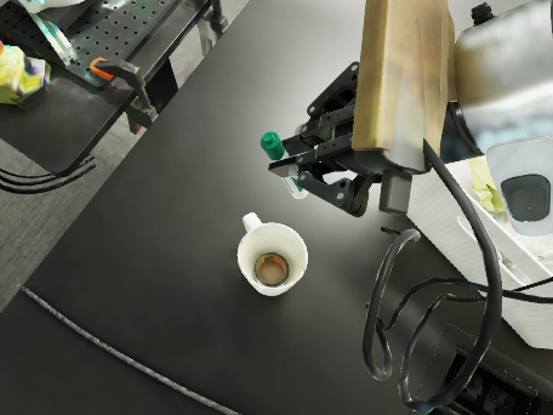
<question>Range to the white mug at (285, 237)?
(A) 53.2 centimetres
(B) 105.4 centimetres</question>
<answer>A</answer>
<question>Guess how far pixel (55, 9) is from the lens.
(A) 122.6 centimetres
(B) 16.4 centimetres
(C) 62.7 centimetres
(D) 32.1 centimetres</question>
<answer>C</answer>
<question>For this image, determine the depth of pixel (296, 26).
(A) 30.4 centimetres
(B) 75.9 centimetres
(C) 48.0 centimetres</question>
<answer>B</answer>
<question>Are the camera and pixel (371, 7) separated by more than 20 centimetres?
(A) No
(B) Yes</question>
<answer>B</answer>
